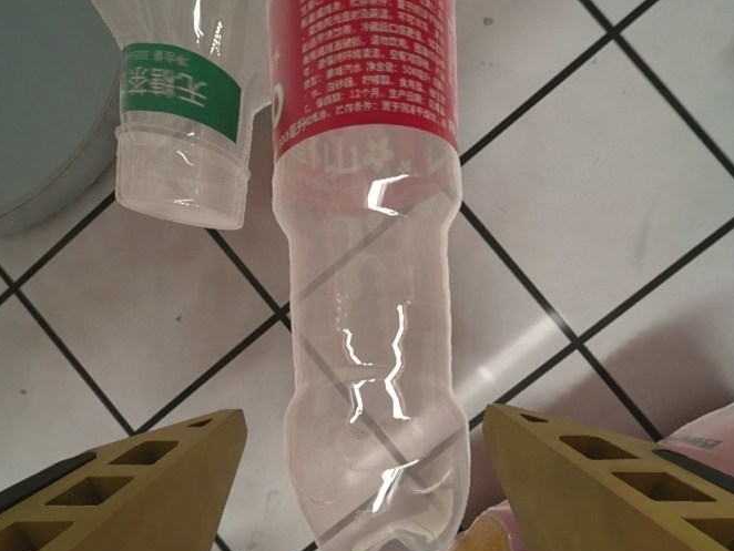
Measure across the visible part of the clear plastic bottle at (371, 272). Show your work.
Real size ~ 4.6 cm
Opposite edges: (290, 275), (449, 270)
Size in the image = sqrt((449 - 290)**2 + (275 - 270)**2) = 159 px
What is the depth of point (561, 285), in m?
0.116
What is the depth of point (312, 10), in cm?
6.1
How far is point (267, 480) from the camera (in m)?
0.126
